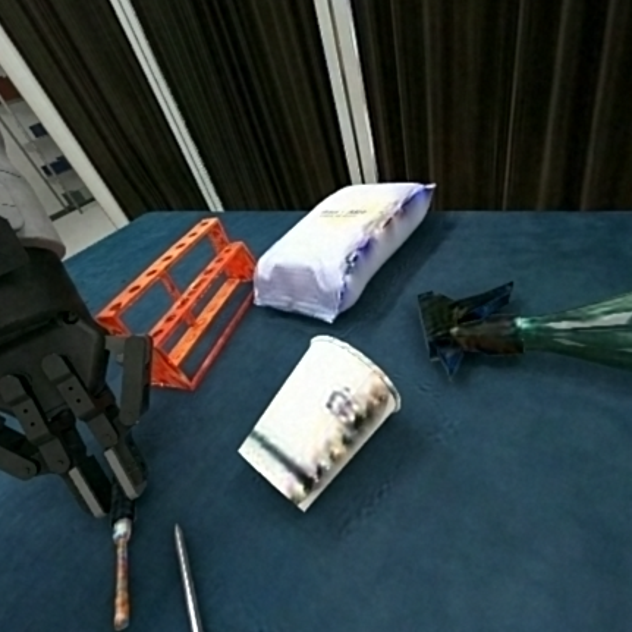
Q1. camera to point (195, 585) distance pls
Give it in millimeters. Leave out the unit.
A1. 195

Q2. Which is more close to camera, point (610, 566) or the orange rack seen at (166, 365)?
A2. point (610, 566)

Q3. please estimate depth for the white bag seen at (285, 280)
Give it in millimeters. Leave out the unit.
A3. 359

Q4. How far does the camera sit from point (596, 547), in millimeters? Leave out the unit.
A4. 165

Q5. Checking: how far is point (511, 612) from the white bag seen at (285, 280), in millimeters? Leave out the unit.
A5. 291

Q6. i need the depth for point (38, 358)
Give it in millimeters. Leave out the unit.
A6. 216

